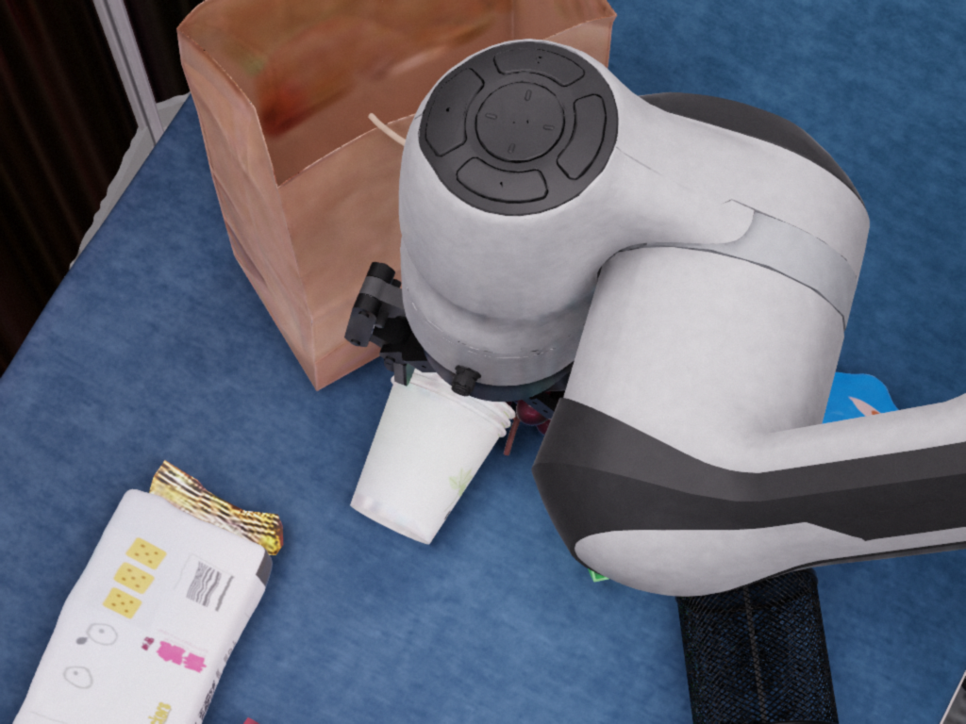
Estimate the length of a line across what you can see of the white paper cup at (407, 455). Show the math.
True size ≈ 6.2 cm
Edge pixels: (374, 438), (467, 485)
Size in the image = √((467 - 374)² + (485 - 438)²) = 104 px
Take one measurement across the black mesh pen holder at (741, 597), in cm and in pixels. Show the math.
True size ≈ 7.9 cm
Edge pixels: (686, 665), (826, 645)
Size in the image = √((826 - 686)² + (665 - 645)²) = 141 px
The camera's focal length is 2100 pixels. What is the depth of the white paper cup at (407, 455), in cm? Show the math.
Distance = focal length × true size / size in the image = 2100 × 6.2 / 104 = 125.2 cm
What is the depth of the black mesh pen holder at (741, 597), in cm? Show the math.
Distance = focal length × true size / size in the image = 2100 × 7.9 / 141 = 117.7 cm
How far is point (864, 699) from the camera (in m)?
1.229
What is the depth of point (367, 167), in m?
1.118
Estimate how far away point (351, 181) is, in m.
1.120
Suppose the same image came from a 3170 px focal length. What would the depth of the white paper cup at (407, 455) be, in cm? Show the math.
Distance = focal length × true size / size in the image = 3170 × 6.2 / 104 = 189.0 cm
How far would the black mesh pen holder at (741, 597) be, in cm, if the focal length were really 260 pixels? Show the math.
Distance = focal length × true size / size in the image = 260 × 7.9 / 141 = 14.6 cm
